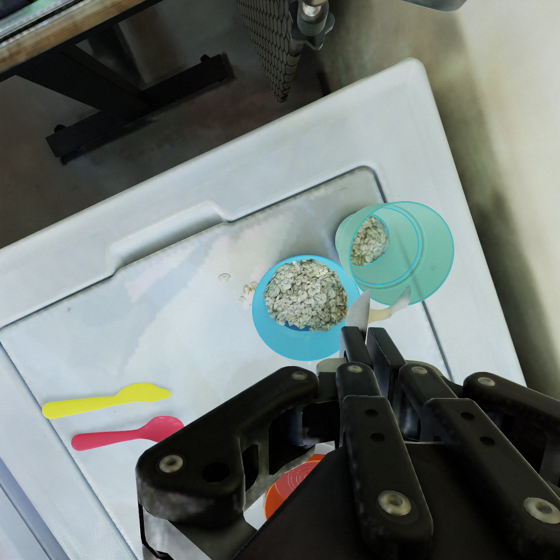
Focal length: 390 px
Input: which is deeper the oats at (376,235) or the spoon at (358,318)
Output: The oats
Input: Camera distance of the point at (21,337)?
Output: Around 483 mm
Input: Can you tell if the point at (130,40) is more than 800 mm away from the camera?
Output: Yes
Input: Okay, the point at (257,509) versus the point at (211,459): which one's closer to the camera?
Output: The point at (211,459)
